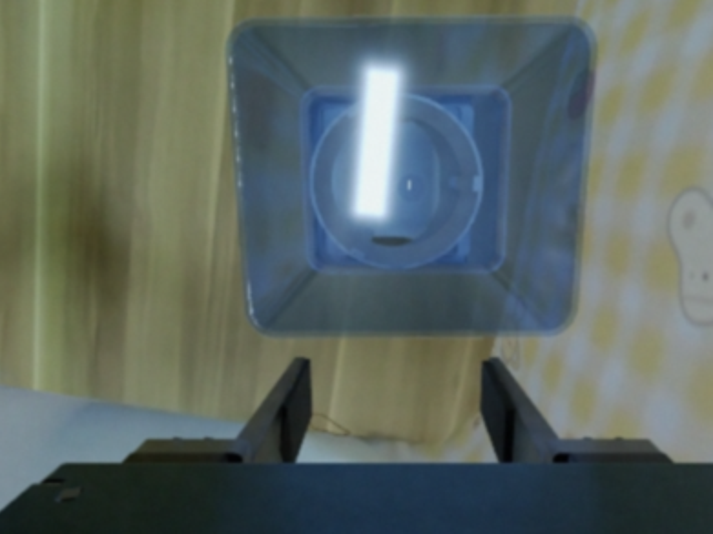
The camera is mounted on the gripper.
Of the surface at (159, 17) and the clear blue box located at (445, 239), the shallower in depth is the clear blue box located at (445, 239).
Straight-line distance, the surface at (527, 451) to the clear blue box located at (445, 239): 6.6 cm.
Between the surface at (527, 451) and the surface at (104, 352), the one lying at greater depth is the surface at (104, 352).
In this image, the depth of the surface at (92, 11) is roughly 43.7 cm.
